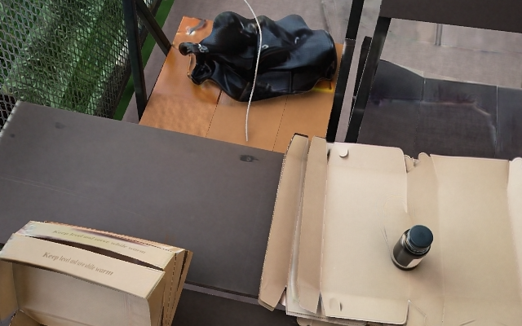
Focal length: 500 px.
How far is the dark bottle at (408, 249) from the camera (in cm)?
65.0
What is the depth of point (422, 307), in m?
0.682
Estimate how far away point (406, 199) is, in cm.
75.9
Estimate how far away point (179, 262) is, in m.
0.630
